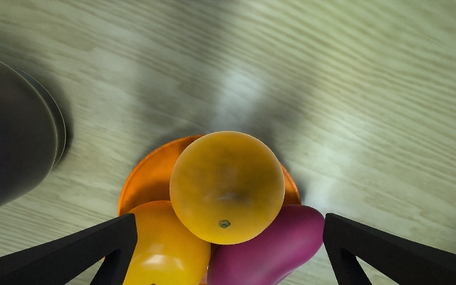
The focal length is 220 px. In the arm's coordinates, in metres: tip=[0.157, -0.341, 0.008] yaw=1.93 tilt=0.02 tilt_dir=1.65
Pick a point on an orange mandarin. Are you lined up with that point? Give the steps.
Orange mandarin: pixel (207, 187)
Spot straight below the gripper: (229, 204)
Gap right in the image ~ -0.012 m
Gap up in the image ~ 0.009 m
Image right, in the arm's axes = (cos(yaw), sin(yaw)) = (cos(1.93), sin(1.93)) = (-0.352, 0.936)
Image up, in the arm's axes = (-sin(yaw), cos(yaw)) = (-0.936, -0.352)
Move = gap right * image right + gap up * image up = -0.012 * (-0.352, 0.936) + 0.009 * (-0.936, -0.352) = (-0.004, -0.014) m
Goal = tip + move = (0.157, -0.341) + (-0.004, -0.014) = (0.153, -0.355) m
Length of the move = sqrt((-0.004)**2 + (-0.014)**2) = 0.015 m
Lined up (within 0.02 m)? 0.015 < 0.02, so yes
